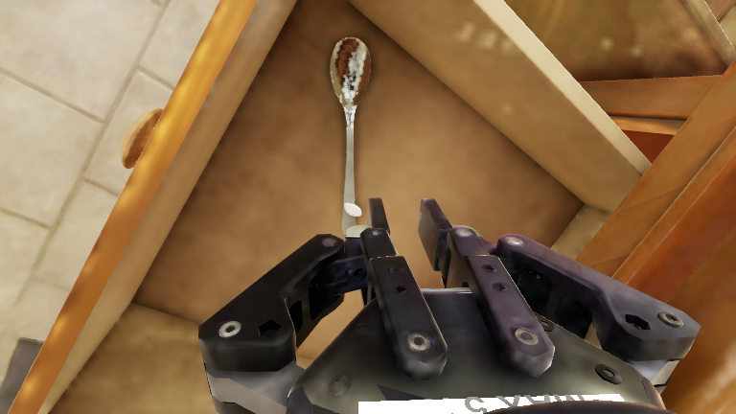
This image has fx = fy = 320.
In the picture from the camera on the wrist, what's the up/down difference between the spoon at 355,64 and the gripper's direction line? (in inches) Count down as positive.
-2.9
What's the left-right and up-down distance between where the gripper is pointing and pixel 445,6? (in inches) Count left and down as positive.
-1.1, -4.1
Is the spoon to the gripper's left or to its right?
left
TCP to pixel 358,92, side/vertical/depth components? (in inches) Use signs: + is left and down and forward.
+0.7, -2.0, +5.3
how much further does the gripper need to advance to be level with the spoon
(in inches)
5.3
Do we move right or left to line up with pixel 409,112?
right
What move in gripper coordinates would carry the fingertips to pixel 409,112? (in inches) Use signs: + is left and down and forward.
-1.2, -1.3, +5.8
